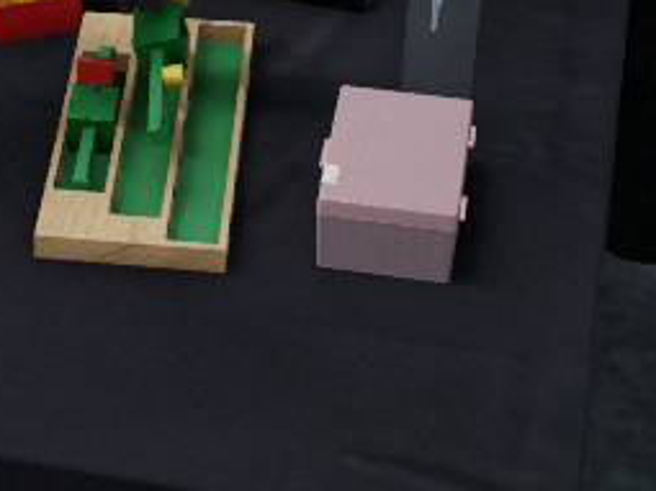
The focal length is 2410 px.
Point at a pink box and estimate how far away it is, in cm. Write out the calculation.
Location: (418, 158)
Edges: (322, 174), (462, 192)
Size in the image = sqrt((462 - 322)^2 + (192 - 174)^2) = 141 px
Physical size: about 8.3 cm
Depth = focal length * physical size / size in the image = 2410 * 8.3 / 141 = 141.9 cm
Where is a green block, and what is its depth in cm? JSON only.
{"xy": [99, 106], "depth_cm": 154.4}
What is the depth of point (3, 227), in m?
1.498
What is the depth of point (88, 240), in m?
1.458
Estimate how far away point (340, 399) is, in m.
1.365
